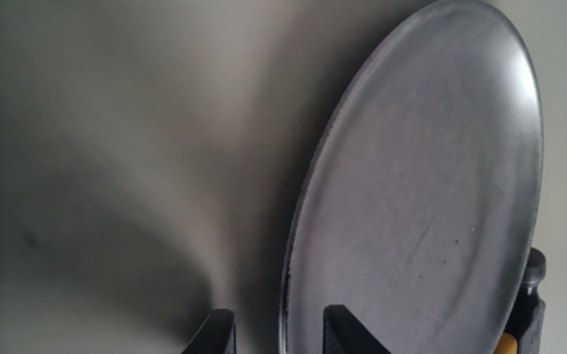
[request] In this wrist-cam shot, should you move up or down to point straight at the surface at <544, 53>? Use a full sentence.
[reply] To point right at the surface at <544, 53>, the image-frame shift for the gripper is up.
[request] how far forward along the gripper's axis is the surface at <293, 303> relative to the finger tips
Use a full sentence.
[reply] Along the gripper's pointing direction, the surface at <293, 303> lies ahead of the fingertips by 14 mm.
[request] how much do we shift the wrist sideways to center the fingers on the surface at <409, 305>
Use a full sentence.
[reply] The left/right gap between the gripper fingers and the surface at <409, 305> measures 64 mm right.
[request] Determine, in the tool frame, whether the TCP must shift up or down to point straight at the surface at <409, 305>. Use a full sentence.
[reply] In the gripper's own frame, the vertical direction toward the surface at <409, 305> is down.
